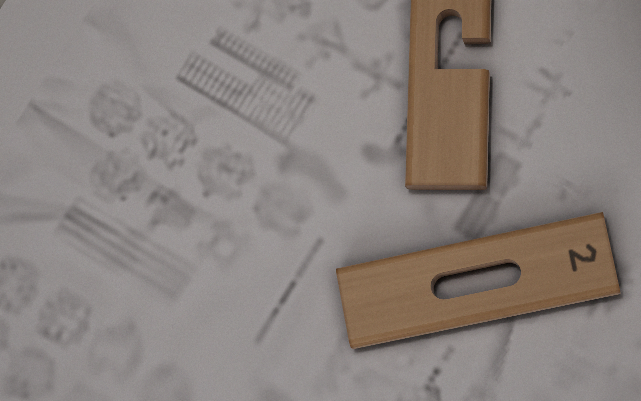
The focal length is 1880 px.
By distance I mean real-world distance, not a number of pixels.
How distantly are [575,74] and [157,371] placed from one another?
6.97 inches

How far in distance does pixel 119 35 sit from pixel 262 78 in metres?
0.056

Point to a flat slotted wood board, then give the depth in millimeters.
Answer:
[562,273], 625 millimeters

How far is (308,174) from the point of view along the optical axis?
2.157 ft

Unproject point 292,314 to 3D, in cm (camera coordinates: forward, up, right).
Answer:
(64.9, -3.9, -1.0)

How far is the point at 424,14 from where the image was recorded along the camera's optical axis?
2.135 ft

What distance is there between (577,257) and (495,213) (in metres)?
0.034

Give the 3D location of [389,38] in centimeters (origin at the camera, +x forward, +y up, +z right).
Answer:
(66.1, 5.7, 2.4)

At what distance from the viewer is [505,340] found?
24.96 inches

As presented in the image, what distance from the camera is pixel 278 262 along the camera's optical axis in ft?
2.144

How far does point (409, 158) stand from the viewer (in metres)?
0.643

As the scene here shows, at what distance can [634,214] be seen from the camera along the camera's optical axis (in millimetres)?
634

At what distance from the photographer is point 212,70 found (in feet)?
2.201

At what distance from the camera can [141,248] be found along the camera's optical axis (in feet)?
2.177

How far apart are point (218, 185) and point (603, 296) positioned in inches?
5.52
